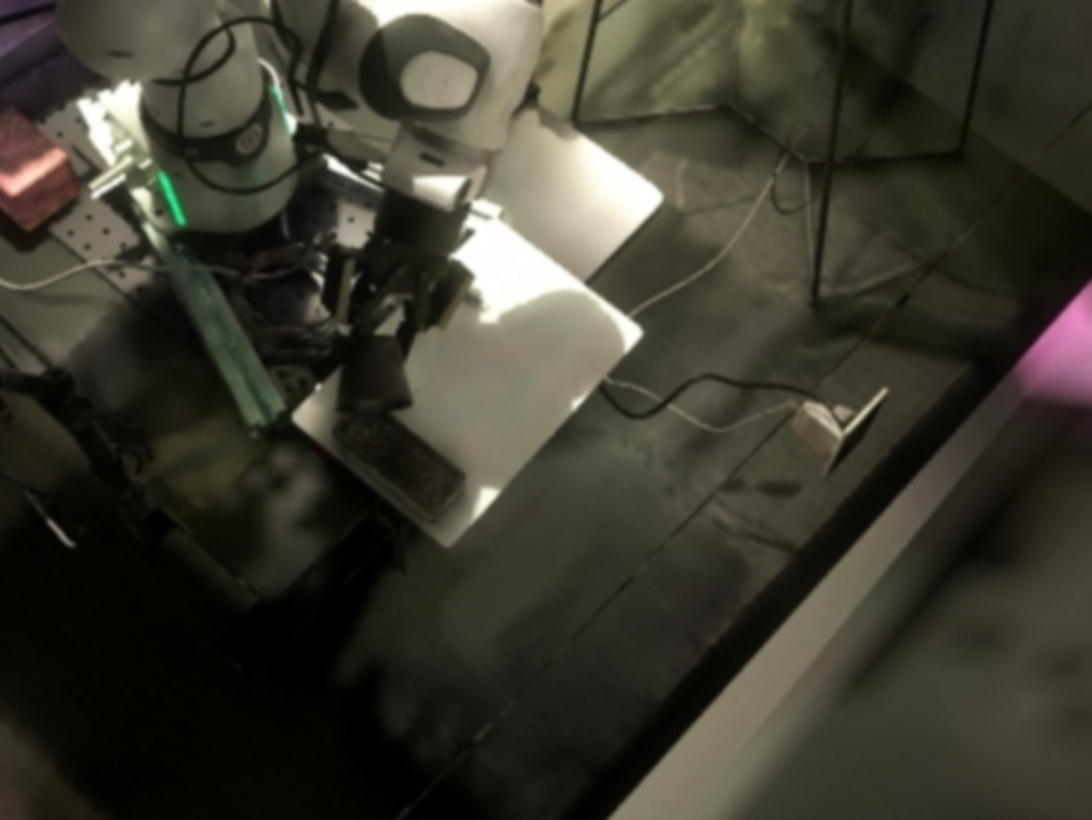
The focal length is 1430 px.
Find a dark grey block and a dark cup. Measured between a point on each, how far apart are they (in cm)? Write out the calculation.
Dark grey block: pixel (408, 483), depth ≈ 130.9 cm
Dark cup: pixel (379, 360), depth ≈ 125.5 cm
Offset across the image ≈ 11.4 cm
Depth offset = 130.9 − 125.5 = 5.4 cm
Straight-line distance = √(offset across the image² + depth offset²) = √(11.4² + 5.4²) = 12.6 cm
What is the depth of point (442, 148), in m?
1.18
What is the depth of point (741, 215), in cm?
245.4
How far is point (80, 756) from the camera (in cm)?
198.0
